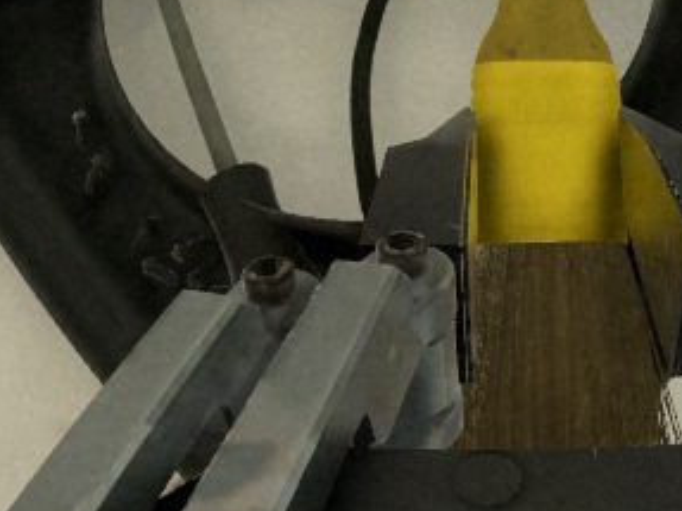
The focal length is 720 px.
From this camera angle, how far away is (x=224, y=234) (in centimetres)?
14.2

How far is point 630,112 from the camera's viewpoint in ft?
0.37

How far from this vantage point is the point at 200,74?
15.1 cm

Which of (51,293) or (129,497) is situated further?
(51,293)

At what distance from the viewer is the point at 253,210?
0.14 metres

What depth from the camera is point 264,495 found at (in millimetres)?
41

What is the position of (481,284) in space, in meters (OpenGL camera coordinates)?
(0.023, -0.005, -0.115)

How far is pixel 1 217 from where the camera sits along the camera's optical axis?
0.16 meters

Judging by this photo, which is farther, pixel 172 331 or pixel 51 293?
pixel 51 293

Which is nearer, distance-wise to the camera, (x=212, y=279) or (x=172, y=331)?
(x=172, y=331)

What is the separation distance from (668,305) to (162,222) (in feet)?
0.37

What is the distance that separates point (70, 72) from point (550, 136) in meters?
0.12

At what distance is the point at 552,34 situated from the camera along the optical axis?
0.12 metres

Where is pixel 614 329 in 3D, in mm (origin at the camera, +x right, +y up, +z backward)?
(43, -12, -108)

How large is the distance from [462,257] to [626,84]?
7.4cm

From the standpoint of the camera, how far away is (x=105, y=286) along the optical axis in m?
0.15
